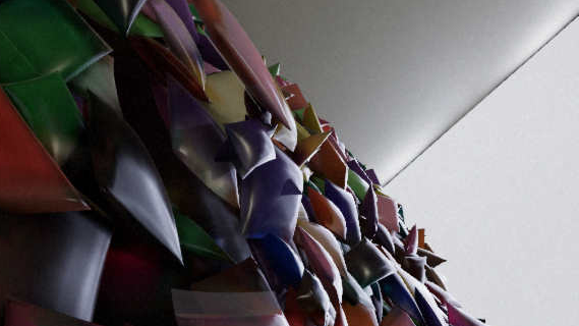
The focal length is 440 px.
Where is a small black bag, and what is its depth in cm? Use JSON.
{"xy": [119, 180], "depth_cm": 15.8}
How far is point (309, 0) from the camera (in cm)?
94.0
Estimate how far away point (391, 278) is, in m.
0.347
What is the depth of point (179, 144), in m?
0.192
